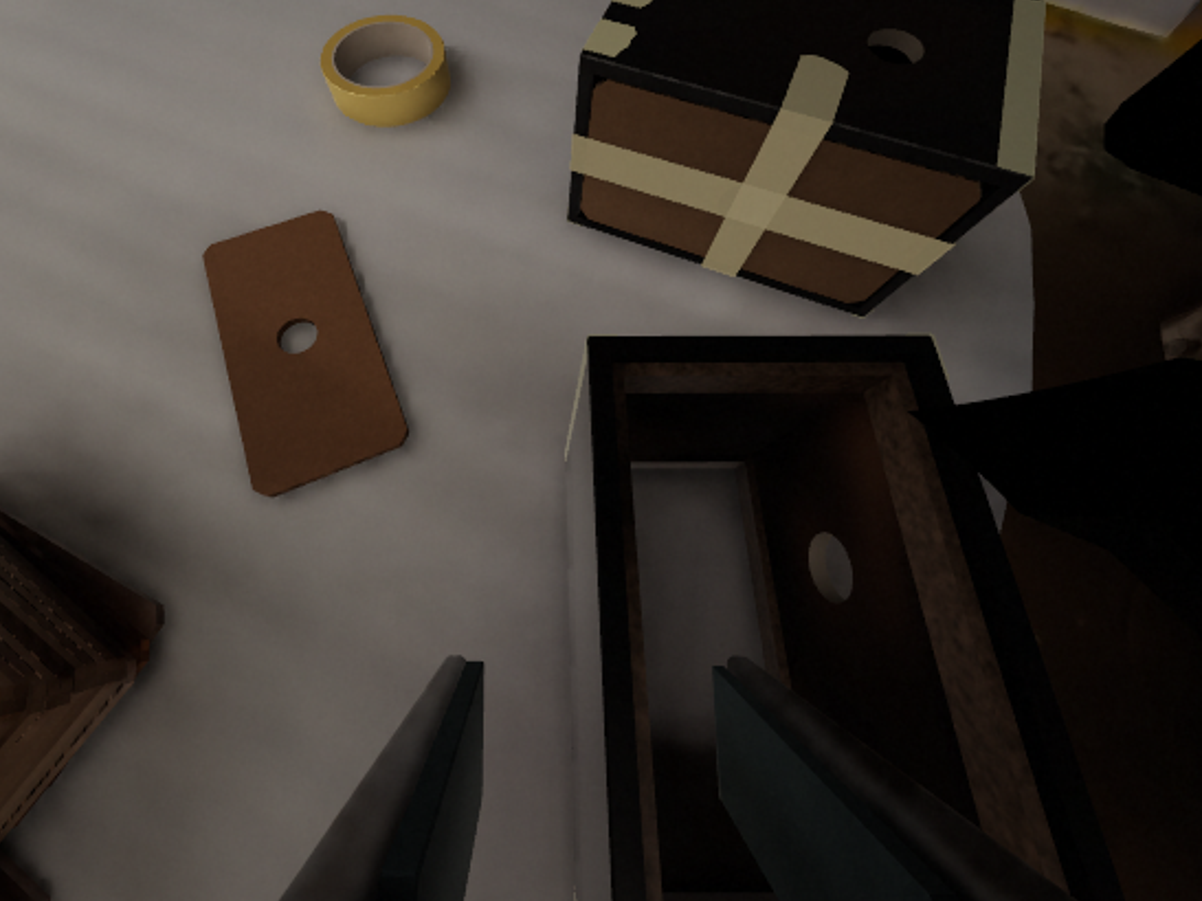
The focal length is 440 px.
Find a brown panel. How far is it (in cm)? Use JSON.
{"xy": [317, 434], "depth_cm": 26.2}
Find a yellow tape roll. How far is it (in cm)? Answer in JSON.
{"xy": [401, 40], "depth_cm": 37.3}
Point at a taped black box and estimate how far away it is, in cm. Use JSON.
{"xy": [853, 95], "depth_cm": 20.9}
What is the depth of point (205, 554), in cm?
24.5
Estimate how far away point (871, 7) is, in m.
0.231
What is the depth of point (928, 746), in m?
0.133
